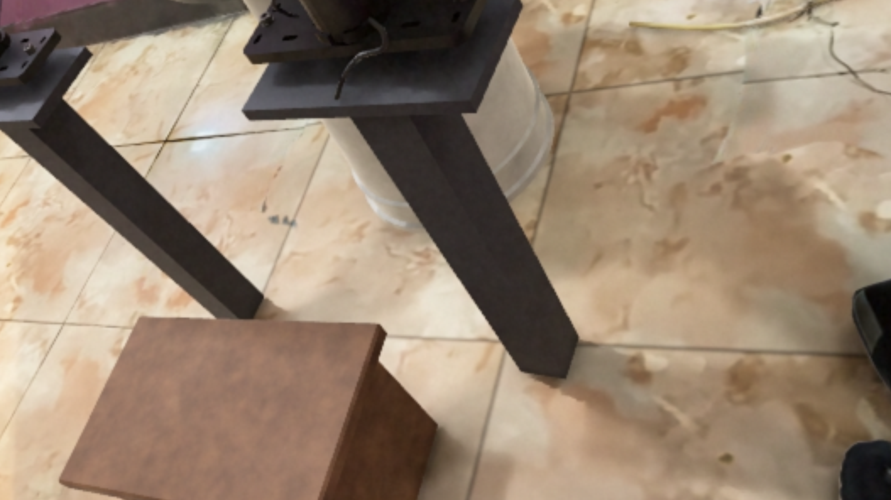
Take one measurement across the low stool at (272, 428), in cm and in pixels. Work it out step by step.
Physical span ≈ 37.5 cm
Edge pixels: (101, 391), (427, 463)
Span in the image = sqrt((427 - 101)^2 + (463 - 391)^2) = 334 px
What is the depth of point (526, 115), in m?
1.090
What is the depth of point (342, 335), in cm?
81.6
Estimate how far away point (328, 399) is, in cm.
77.9
